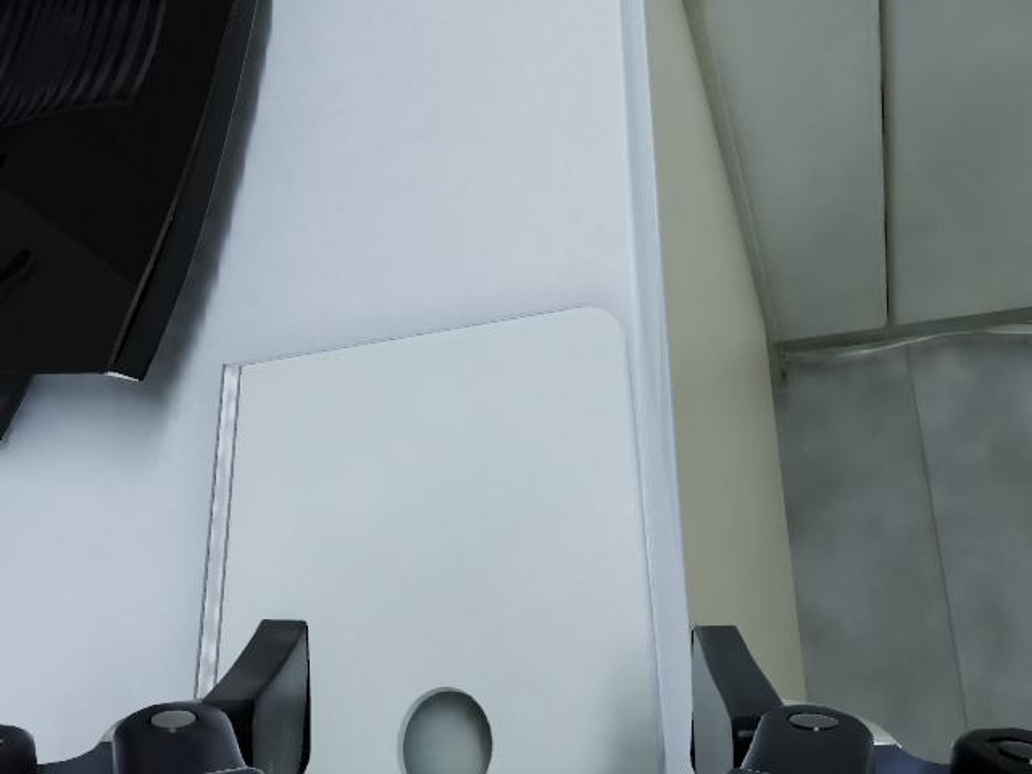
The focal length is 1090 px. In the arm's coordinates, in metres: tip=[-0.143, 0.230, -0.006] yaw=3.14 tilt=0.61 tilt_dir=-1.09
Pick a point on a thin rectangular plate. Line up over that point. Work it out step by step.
Thin rectangular plate: at (212, 590)
Going straight down, the gripper lands at: (573, 706)
Gap right in the image ≈ -0.079 m
Gap up in the image ≈ 0.028 m
Image right, in the arm's axes = (cos(yaw), sin(yaw)) = (cos(3.14), sin(3.14)) = (-1.000, 0.002)
Image up, in the arm's axes = (-sin(yaw), cos(yaw)) = (-0.002, -1.000)
Move = gap right · image right + gap up · image up = -0.079 · (-1.000, 0.002) + 0.028 · (-0.002, -1.000) = (0.079, -0.028) m
New position = tip + move = (-0.143, 0.230) + (0.079, -0.028) = (-0.064, 0.202) m
Distance to move = √(0.079² + (-0.028)²) = 0.084 m
Already lined up (within 0.02 m)? 0.084 ≥ 0.02, so no
